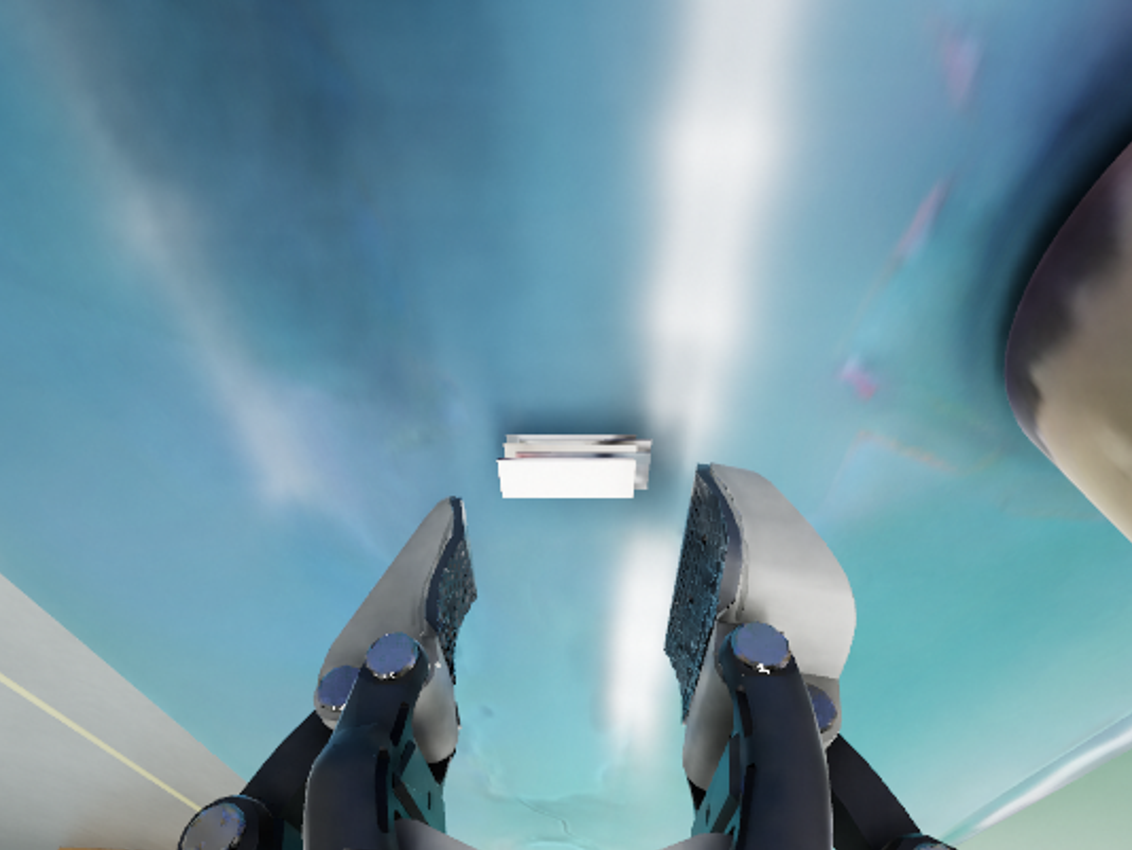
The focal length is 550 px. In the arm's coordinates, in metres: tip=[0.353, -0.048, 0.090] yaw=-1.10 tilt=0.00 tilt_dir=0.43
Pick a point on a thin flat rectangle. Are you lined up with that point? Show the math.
Thin flat rectangle: at (524, 473)
Where the gripper would land: (575, 484)
Offset right in the picture ≈ -0.013 m
Offset up in the picture ≈ 0.003 m
Picture right, in the arm's axes = (cos(yaw), sin(yaw)) = (cos(-1.10), sin(-1.10)) = (0.454, -0.891)
Picture up, in the arm's axes = (-sin(yaw), cos(yaw)) = (0.891, 0.454)
Move = offset right * picture right + offset up * picture up = -0.013 * (0.454, -0.891) + 0.003 * (0.891, 0.454) = (-0.003, 0.013) m
Target = tip + move = (0.353, -0.048) + (-0.003, 0.013) = (0.350, -0.035) m
Length of the move = sqrt((-0.003)^2 + 0.013^2) = 0.013 m
Lined up (within 0.02 m)? 0.013 < 0.02, so yes
